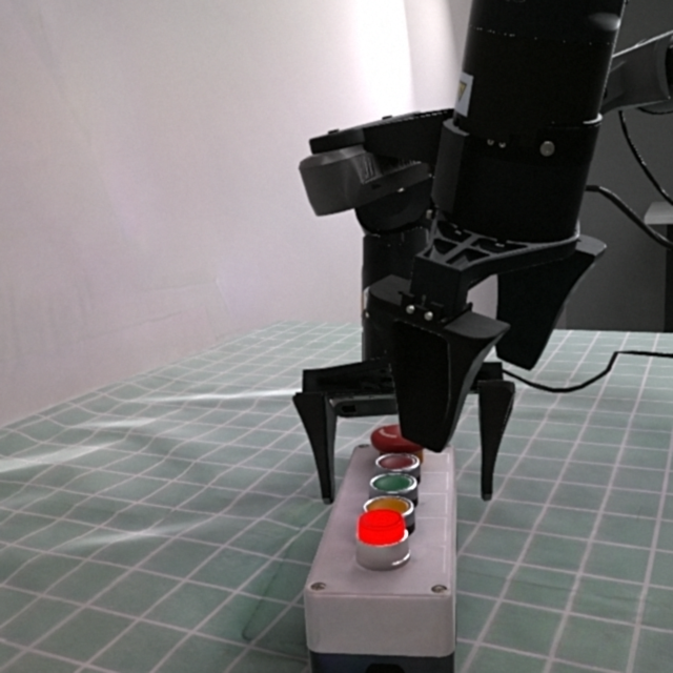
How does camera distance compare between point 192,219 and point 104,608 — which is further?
point 192,219

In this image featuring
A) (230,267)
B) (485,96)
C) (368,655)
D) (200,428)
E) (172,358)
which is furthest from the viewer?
(230,267)

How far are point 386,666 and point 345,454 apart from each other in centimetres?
33.9

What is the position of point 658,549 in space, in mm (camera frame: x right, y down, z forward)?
(201, 133, 500)

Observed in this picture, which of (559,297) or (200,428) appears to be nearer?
(559,297)

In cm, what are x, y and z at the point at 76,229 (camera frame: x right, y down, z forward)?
(-29.3, -12.0, 90.0)

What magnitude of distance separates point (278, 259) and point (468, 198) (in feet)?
3.285

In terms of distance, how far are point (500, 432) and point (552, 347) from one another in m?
0.522

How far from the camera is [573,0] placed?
0.281m

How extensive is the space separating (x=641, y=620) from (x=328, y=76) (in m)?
1.213

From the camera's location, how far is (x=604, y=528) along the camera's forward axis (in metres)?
0.532

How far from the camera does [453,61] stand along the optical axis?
2106 mm

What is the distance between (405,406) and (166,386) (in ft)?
2.114

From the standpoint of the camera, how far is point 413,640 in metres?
0.352

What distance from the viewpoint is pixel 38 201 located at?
2.785 feet

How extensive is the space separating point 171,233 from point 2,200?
10.91 inches

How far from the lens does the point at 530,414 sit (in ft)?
2.513

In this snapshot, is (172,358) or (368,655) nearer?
(368,655)

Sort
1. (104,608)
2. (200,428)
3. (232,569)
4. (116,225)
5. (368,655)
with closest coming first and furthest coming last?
1. (368,655)
2. (104,608)
3. (232,569)
4. (200,428)
5. (116,225)

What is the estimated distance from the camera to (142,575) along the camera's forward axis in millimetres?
508

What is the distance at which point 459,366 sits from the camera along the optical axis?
1.010 ft

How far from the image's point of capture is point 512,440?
2.306ft

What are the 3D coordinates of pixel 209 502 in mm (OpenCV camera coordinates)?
(-97, 127, 613)
